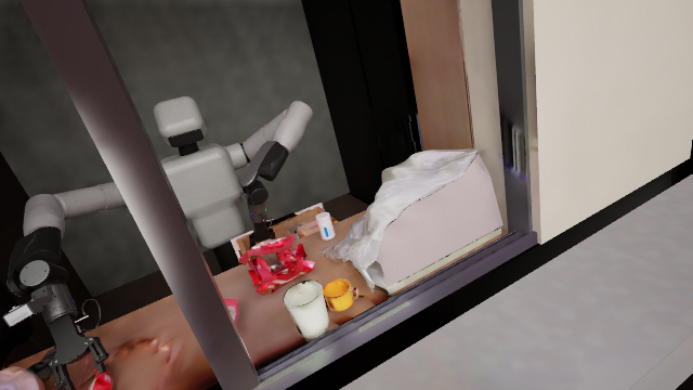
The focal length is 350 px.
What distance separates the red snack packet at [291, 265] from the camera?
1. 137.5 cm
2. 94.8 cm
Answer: 2
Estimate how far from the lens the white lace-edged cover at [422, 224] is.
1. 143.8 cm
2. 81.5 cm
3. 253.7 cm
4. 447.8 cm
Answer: 2
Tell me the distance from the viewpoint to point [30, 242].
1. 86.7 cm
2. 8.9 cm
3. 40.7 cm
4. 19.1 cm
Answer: 1
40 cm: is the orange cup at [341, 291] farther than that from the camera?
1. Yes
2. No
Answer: 1
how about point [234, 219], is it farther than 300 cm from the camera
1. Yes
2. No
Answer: 2
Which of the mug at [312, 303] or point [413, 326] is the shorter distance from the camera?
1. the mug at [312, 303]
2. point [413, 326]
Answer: 1
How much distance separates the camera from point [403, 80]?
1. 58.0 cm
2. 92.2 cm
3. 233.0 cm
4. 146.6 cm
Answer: 3
